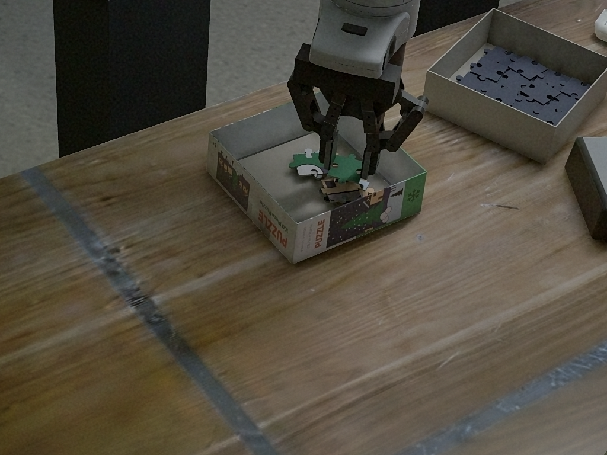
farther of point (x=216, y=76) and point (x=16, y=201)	Point (x=216, y=76).
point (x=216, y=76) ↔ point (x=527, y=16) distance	1.38 m.
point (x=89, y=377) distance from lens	1.25 m.
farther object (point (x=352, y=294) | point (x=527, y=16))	Point (x=527, y=16).
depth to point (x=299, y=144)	1.49 m.
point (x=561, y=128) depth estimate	1.50 m.
